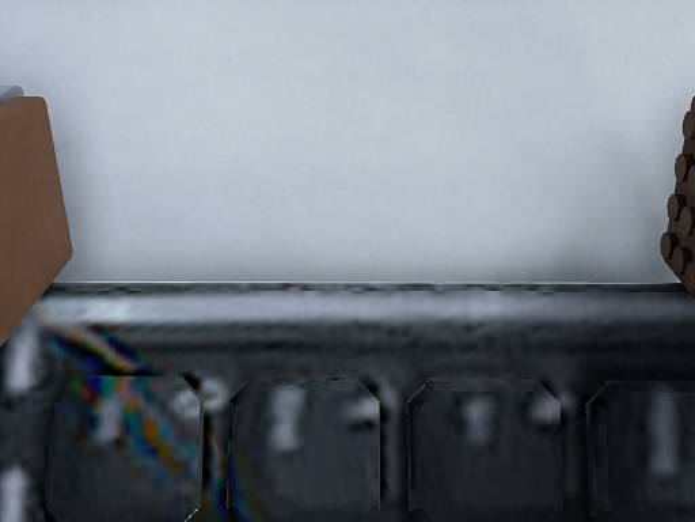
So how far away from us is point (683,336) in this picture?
Looks like 8.5 cm.
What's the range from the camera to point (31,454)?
It's 8.5 cm away.
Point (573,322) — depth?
The camera is 8.6 cm from point (573,322).
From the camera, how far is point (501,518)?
About 8.0 cm from the camera.
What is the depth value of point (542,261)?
The camera is 10.1 cm from point (542,261).
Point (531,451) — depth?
Somewhere near 8.1 cm.
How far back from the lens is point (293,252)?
It's 10.2 cm away.
